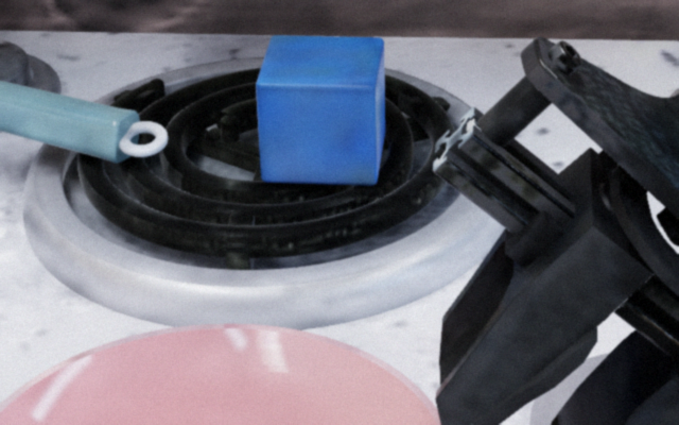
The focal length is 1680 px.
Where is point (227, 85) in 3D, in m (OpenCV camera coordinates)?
(-0.033, -0.037, 0.494)

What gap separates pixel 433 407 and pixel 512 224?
69mm

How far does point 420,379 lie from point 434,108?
0.104m

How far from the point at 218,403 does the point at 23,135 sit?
13.1 cm

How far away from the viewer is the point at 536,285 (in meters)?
0.281

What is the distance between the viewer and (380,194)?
0.441 metres

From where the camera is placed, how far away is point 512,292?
284 mm

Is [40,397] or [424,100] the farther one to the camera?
[424,100]

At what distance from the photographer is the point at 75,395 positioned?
35.4 centimetres

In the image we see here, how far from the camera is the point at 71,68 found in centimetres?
54.6

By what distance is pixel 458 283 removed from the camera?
433 millimetres

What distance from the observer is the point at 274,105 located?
42.8 cm

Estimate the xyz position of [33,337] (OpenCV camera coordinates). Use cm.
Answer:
(-7.6, 3.1, 41.8)

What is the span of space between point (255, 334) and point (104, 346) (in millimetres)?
33

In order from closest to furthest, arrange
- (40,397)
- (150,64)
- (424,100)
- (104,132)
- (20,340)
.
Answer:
(40,397), (20,340), (104,132), (424,100), (150,64)

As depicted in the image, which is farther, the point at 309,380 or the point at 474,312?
the point at 309,380

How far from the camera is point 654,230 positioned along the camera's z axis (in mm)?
278
